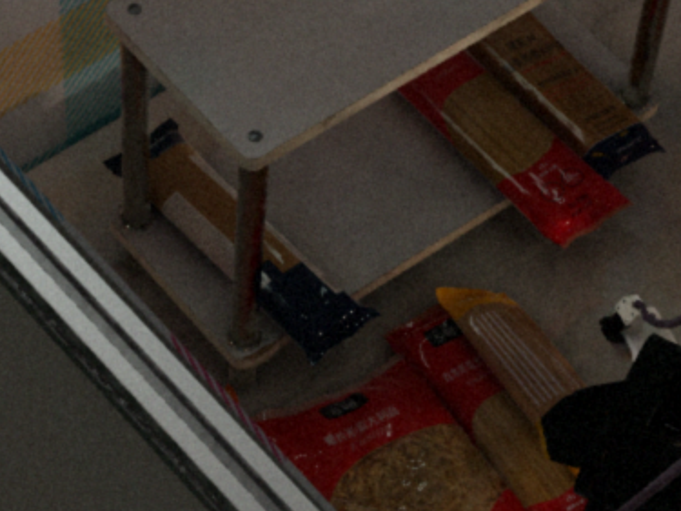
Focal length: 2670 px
I need the depth offset of the red spaghetti bag at [549, 197] relative to the spot at pixel [104, 264], please.
a) 1.92m b) 1.09m c) 3.37m
b
Tell me which of the yellow spaghetti bag at [511, 337] and the spot at pixel [118, 460] is more distant from the lens.
a) the spot at pixel [118, 460] b) the yellow spaghetti bag at [511, 337]
b
is the spot at pixel [393, 50] further away than 1.5m from cam
a) No b) Yes
b
How far does the camera sit from the spot at pixel [162, 230]?
a) 2.38m b) 5.12m c) 1.11m
a
Please tell me the depth of the spot at pixel [17, 357] as seen from the camera.
a) 2.86m b) 0.76m c) 5.55m d) 1.48m
d
What distance is the spot at pixel [88, 180] from the camera at?
a) 5.23m b) 2.49m
b
The spot at pixel [558, 504] is how far from the camera?
a) 2.29m b) 3.51m
a
